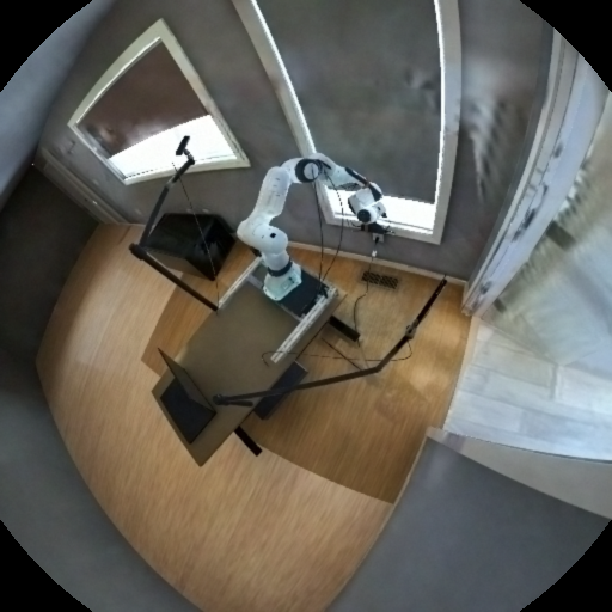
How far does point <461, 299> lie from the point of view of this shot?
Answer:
about 1.72 m
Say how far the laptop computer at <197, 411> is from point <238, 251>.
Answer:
about 1.79 m
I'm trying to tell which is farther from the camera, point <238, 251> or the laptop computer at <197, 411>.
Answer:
point <238, 251>
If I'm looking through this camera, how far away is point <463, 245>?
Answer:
about 1.39 m
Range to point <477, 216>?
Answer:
about 1.13 m
